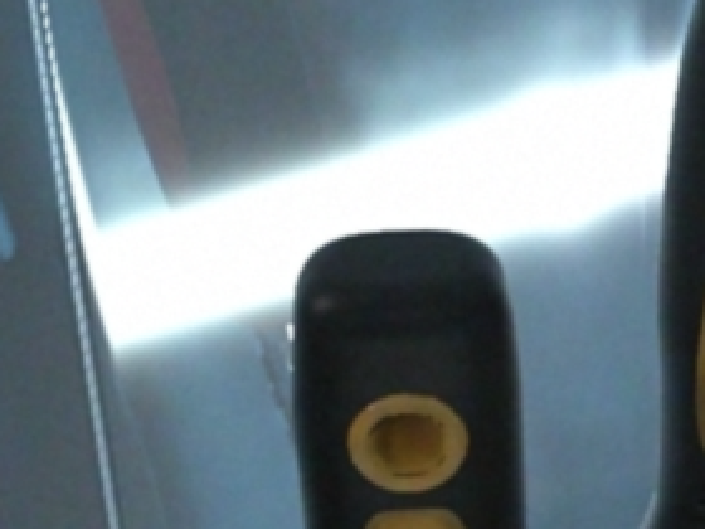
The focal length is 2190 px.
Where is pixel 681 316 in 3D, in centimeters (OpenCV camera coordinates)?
(2.3, 0.4, 15.3)

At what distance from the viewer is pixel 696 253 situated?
149 millimetres

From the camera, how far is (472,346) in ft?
0.485

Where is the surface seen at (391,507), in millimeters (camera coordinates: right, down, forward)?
(3, 17, 154)

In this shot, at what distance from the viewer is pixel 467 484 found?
15.3 centimetres

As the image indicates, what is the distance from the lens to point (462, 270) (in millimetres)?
148

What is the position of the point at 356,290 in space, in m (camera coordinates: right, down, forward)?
(0.000, 0.002, 0.147)

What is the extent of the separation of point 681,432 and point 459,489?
0.018 meters

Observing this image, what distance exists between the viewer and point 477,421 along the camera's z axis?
0.494 ft

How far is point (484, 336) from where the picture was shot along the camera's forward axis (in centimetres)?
14.8

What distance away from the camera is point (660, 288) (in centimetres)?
15.4

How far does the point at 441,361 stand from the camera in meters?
0.148

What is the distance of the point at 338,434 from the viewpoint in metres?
0.151
